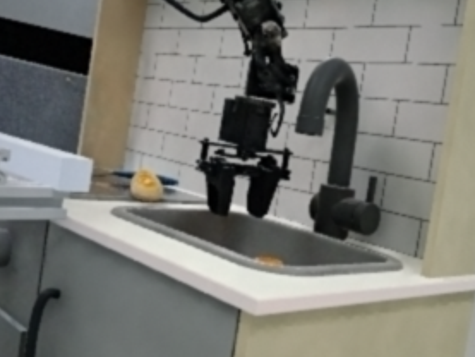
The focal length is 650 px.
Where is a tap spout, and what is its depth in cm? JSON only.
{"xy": [311, 107], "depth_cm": 56.3}
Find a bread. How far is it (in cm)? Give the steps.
Location: (143, 186)
Edge pixels: (130, 185), (162, 185)
Apparent span = 162 - 130 = 32 px
True span ≈ 3.4 cm
Depth = focal length × true span / apparent span = 650 × 3.4 / 32 = 69.1 cm
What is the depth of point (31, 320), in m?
0.545
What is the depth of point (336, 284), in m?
0.449
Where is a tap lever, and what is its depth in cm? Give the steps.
Location: (367, 215)
Edge pixels: (360, 235), (375, 190)
Apparent span = √((375 - 360)² + (235 - 190)²) = 47 px
True span ≈ 4.6 cm
Depth = focal length × true span / apparent span = 650 × 4.6 / 47 = 63.6 cm
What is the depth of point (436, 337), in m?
0.543
